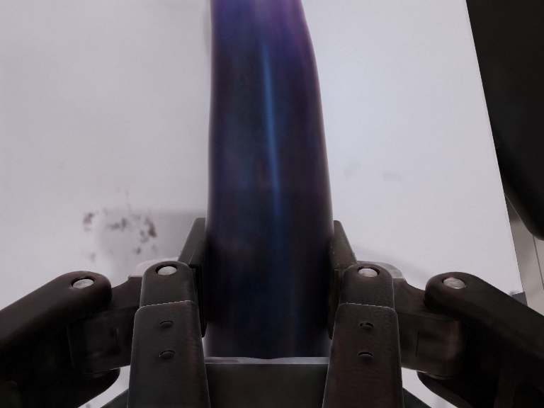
Which is farther from the spot the photo was taken from, point <486, 289> or point <424, 273>? Reply in plain English.
point <424, 273>
Which one's nearer, point <230, 97> or point <452, 220>? Reply in plain English.
Point <230, 97>, it seems.
Q: distance between point <230, 97> and point <486, 289>? (in metres) Reply in plain English.
The distance is about 0.080 meters.
Find the depth of point <418, 263>. (in metres) Reply in plain English.
Point <418, 263> sits about 0.232 meters away.
Please tell me the depth of point <183, 197> as seen from the camera. (in metres) Reply in plain English.
About 0.229 meters from the camera.
